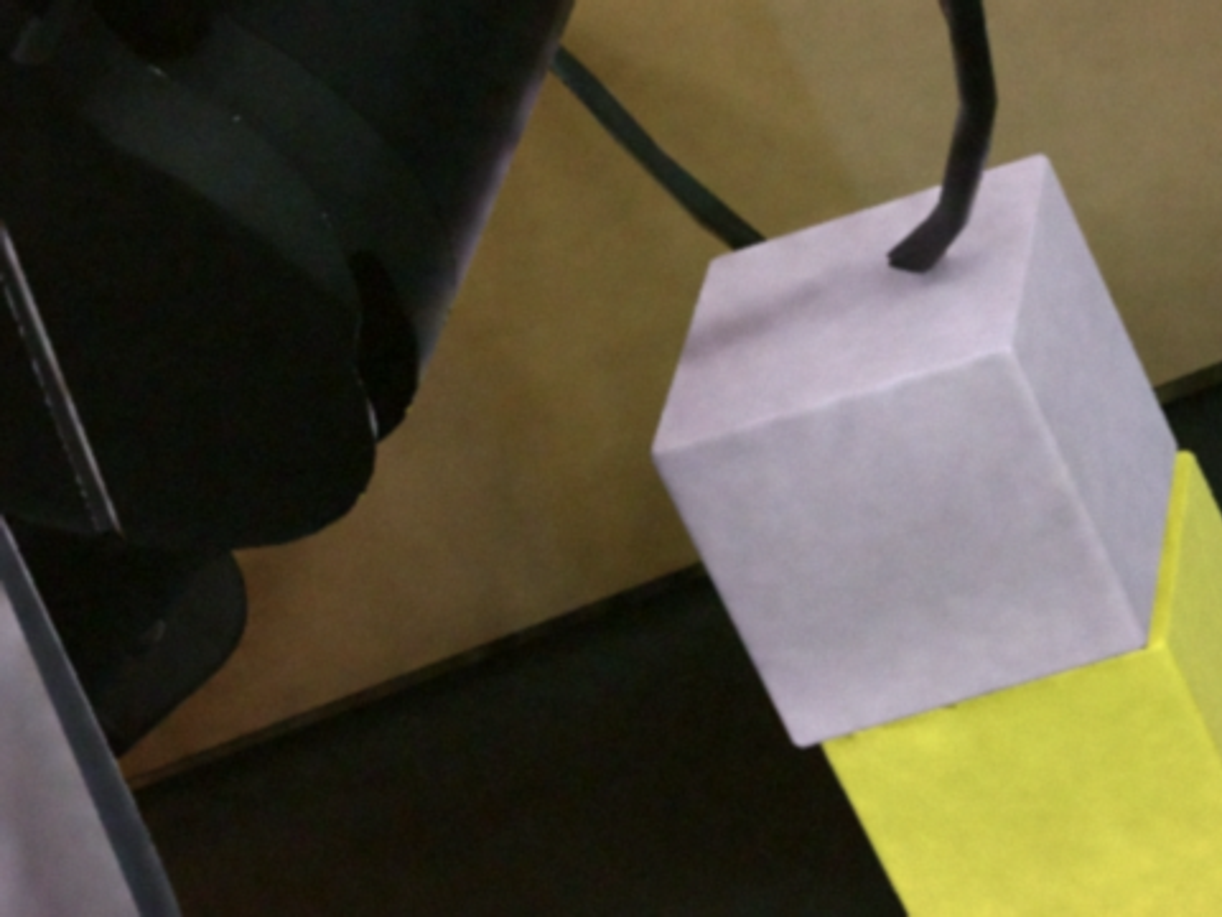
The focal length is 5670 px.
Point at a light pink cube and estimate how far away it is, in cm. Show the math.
Location: (1027, 487)
Endpoints: (839, 219), (991, 692)
Size in pixels = √((991 − 839)² + (692 − 219)²) = 497 px
Physical size ≈ 4.8 cm
Depth = focal length × physical size ÷ size in pixels = 5670 × 4.8 ÷ 497 = 54.8 cm
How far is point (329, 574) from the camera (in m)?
0.625
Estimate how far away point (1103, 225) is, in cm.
60.6
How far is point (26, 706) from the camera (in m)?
0.109
